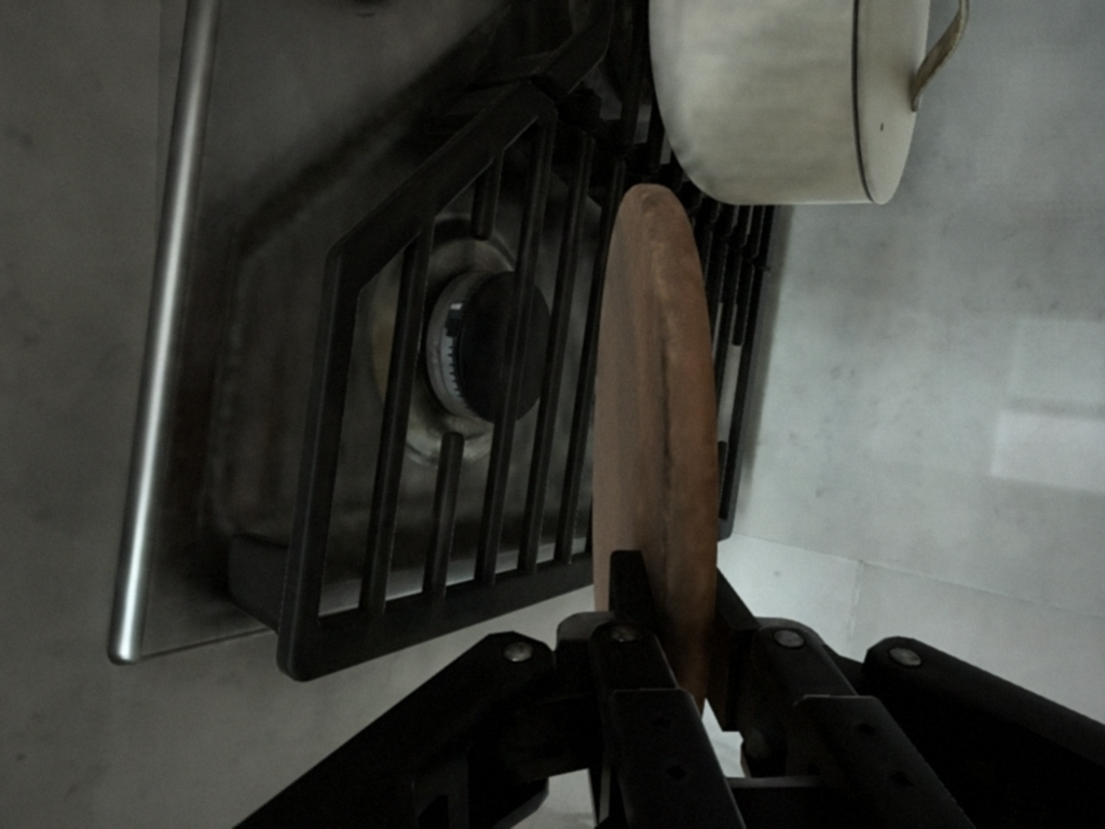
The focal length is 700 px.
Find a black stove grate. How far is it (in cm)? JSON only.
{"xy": [308, 653], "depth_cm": 23.7}
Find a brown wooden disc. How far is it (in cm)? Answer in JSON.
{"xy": [676, 401], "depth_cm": 13.6}
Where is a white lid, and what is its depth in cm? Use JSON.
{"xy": [886, 30], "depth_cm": 33.6}
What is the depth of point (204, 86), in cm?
22.4
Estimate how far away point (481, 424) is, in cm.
40.2
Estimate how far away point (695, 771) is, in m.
0.082
